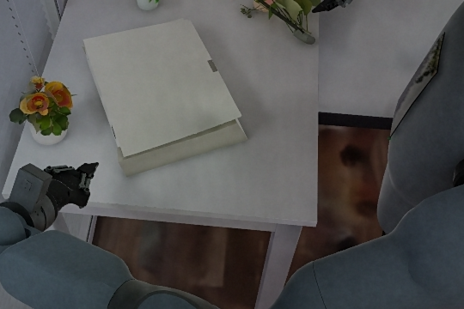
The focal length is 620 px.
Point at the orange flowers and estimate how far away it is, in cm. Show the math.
Pixel: (49, 109)
Endpoints: (21, 97), (69, 123)
Apparent span = sqrt((69 - 21)**2 + (123 - 97)**2) = 55 px
True span ~ 10.2 cm
Depth = focal length * true span / apparent span = 620 * 10.2 / 55 = 115.0 cm
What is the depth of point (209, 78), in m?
1.260
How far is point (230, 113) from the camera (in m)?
1.206
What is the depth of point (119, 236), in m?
1.986
